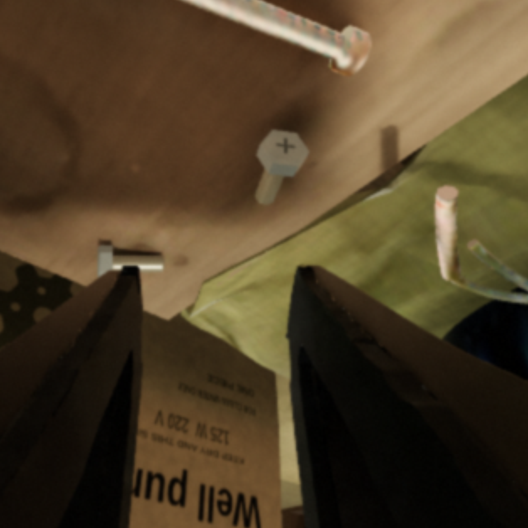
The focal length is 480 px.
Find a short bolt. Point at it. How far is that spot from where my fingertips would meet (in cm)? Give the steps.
Where the fingertips would meet: pixel (214, 298), depth ≈ 8.2 cm
Short bolt: pixel (279, 148), depth ≈ 10.4 cm
Ahead = object depth − fingertip depth = 10.4 − 8.2 = 2.2 cm
Right of the fingertips ≈ 1.4 cm
Down from the fingertips ≈ -3.0 cm
Straight-line distance = √(ahead² + right² + down²) = √(2.2² + 1.4² + (-3.0)²) = 4.0 cm
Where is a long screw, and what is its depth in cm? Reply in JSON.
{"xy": [244, 10], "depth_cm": 8.2}
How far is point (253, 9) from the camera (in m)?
0.082
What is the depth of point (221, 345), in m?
0.536
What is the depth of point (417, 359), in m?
0.044
